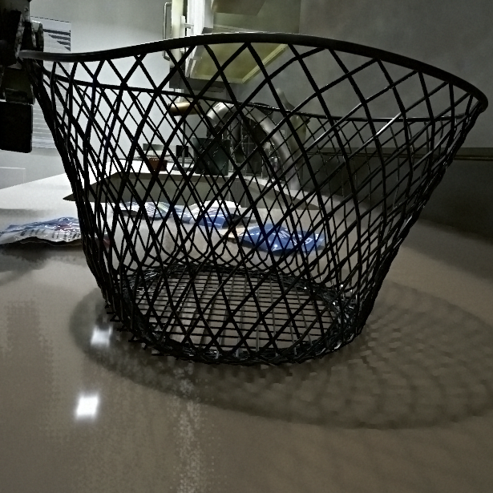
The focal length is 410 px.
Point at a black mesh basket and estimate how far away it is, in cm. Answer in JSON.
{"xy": [133, 318], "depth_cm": 15.2}
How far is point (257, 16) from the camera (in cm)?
127.5
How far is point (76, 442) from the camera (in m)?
0.11
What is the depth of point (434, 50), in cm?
64.2
